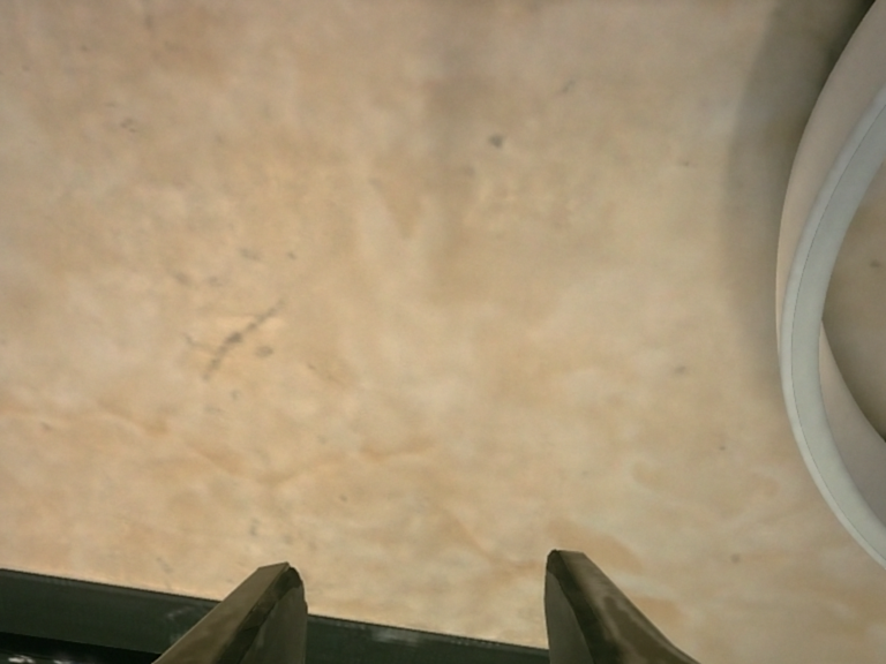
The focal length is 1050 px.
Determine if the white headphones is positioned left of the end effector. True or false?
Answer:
false
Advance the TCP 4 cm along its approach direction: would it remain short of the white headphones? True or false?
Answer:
true
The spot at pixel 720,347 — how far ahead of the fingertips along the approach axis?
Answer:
roughly 9.0 cm
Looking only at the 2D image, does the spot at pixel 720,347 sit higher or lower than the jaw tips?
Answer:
higher
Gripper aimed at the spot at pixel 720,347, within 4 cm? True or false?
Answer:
false
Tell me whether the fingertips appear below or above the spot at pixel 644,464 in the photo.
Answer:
below
